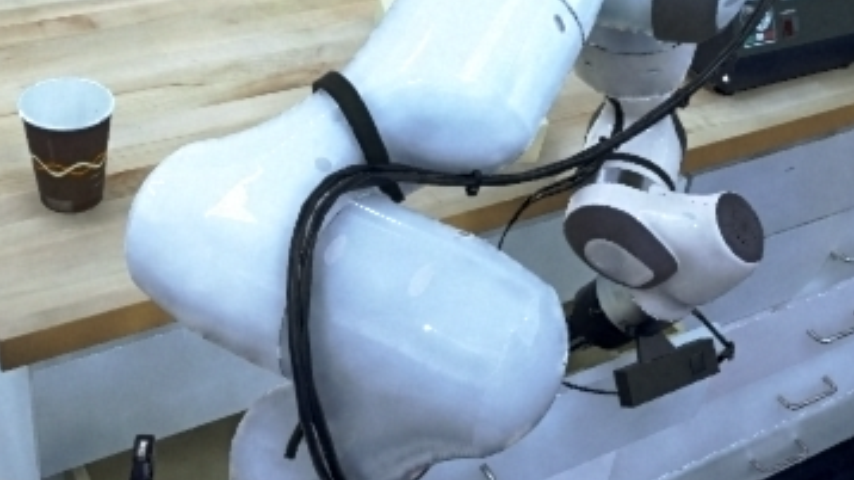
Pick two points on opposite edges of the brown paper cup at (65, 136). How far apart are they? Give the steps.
True size ~ 12.8 cm
Edges: (65, 79), (65, 212)
Size in the image = 212 - 79 = 133 px
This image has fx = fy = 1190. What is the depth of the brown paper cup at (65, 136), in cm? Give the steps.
Depth = focal length * true size / size in the image = 1190 * 12.8 / 133 = 114.5 cm
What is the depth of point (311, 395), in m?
0.577
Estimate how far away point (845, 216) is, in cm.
163.7
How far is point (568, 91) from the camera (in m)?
1.444
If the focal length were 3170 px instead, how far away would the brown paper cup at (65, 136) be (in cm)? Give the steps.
Depth = focal length * true size / size in the image = 3170 * 12.8 / 133 = 305.1 cm
